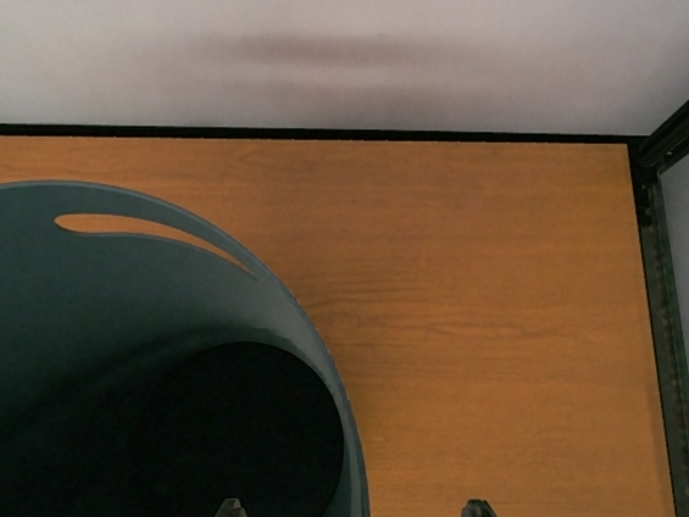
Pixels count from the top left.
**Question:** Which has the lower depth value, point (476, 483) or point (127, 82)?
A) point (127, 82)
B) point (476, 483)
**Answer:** B)

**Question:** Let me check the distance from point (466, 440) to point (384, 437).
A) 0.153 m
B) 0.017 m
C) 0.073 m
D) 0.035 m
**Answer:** C)

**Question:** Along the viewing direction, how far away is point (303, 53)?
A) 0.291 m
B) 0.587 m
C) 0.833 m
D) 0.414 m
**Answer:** D)

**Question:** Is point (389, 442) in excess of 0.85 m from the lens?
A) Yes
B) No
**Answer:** B)

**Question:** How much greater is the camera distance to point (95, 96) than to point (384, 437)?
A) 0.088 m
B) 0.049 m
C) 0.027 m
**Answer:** A)

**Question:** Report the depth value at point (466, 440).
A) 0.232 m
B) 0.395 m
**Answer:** B)

